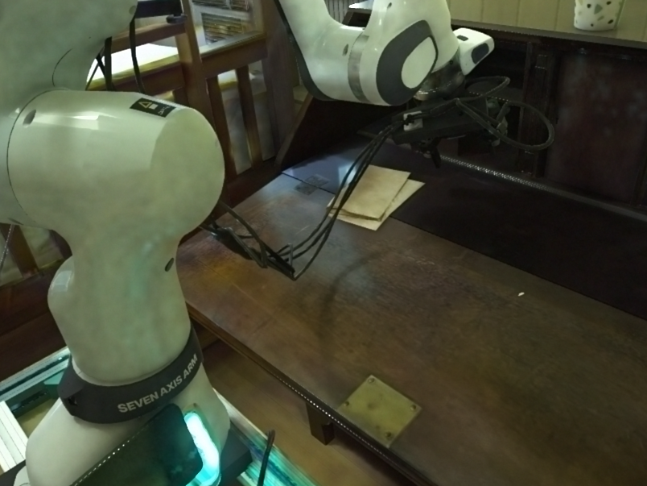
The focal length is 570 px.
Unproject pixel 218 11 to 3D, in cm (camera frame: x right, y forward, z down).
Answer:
(-32.9, 180.9, -72.3)

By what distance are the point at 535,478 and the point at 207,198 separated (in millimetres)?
442

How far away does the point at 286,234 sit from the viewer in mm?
974

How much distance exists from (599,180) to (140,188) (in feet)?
2.650

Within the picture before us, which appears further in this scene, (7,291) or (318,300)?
(7,291)

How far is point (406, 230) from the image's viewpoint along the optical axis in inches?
36.41

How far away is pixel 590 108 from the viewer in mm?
903

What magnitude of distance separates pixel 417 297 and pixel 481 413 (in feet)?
0.658

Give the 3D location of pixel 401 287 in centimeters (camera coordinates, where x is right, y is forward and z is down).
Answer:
(11.3, 83.0, 6.4)

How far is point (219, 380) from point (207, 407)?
1250 mm

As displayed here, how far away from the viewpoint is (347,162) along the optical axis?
1.142m

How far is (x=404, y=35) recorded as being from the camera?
2.325 feet

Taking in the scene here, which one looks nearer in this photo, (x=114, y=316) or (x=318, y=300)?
(x=114, y=316)

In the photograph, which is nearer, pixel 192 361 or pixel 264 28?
pixel 192 361

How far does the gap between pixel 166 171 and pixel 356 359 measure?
44.2 centimetres

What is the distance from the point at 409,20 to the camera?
717 millimetres

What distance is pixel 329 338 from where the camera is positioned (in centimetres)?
78.1

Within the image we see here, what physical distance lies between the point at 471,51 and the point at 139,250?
588 mm

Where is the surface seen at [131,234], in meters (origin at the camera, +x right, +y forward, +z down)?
(-0.135, 0.403, -0.006)

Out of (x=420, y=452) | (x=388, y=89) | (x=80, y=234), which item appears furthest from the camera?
(x=388, y=89)

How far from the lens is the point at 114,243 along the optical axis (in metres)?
0.409

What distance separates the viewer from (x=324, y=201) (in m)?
1.029

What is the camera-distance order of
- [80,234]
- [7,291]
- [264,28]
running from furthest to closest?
[264,28] > [7,291] > [80,234]
